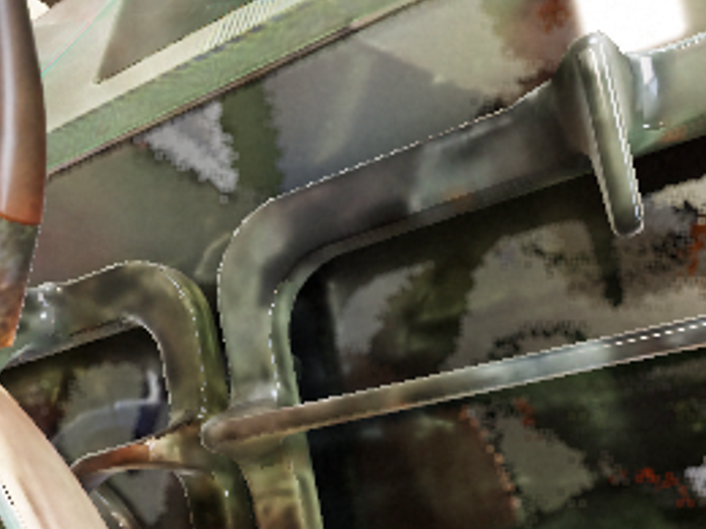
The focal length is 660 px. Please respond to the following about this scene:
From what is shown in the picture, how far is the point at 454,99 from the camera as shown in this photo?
0.208 metres

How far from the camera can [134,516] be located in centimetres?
21.7

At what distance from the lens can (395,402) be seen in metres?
0.138

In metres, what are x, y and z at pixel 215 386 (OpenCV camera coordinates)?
(-0.042, 0.037, 0.191)

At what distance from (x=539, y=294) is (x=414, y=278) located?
0.035 meters

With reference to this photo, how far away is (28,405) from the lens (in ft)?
0.795

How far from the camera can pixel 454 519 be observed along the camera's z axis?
0.182 m

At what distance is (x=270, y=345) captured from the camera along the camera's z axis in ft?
0.601

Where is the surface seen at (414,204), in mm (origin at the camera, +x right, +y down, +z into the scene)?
(14, -13, 177)

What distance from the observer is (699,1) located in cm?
19.1

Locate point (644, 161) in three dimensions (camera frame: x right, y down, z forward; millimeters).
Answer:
(72, -23, 187)

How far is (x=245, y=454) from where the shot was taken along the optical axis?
165mm

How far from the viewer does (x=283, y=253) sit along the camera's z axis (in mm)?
186
